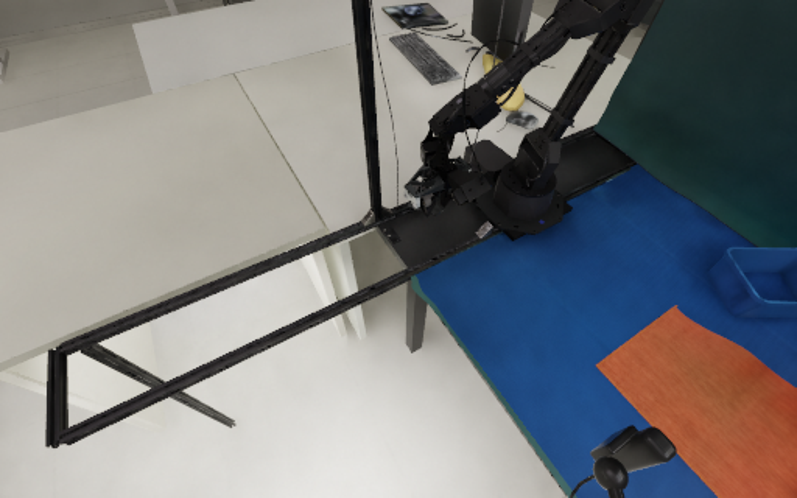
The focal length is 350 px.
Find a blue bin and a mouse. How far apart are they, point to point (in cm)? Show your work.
Blue bin: pixel (769, 260), depth ≈ 72.2 cm
Mouse: pixel (516, 119), depth ≈ 110.6 cm
Difference across the image ≈ 58.5 cm
Depth difference = 110.6 - 72.2 = 38.4 cm
Straight-line distance = √(difference across the image² + depth difference²) = √(58.5² + 38.4²) = 70.0 cm
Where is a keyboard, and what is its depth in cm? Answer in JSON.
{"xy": [435, 67], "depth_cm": 131.9}
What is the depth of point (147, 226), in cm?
87.5
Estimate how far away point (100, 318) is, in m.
0.725
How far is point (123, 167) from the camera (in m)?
1.012
